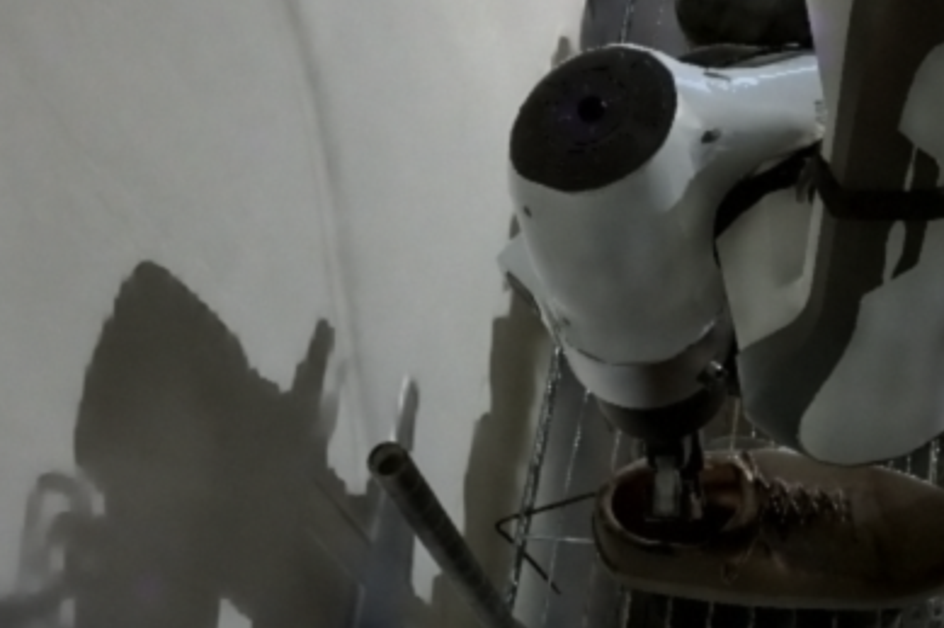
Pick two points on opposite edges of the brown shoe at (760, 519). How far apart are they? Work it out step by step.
Actual span ≈ 11.4 cm
Edges: (760, 449), (760, 605)
Apparent span = 605 - 449 = 156 px
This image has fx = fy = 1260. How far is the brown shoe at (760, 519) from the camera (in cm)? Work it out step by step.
Depth = focal length * actual span / apparent span = 1260 * 11.4 / 156 = 92.1 cm
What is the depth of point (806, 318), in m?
0.460
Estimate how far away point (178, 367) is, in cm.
52.8
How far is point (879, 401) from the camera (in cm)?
47.7
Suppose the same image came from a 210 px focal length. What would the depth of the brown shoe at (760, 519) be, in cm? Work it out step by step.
Depth = focal length * actual span / apparent span = 210 * 11.4 / 156 = 15.3 cm
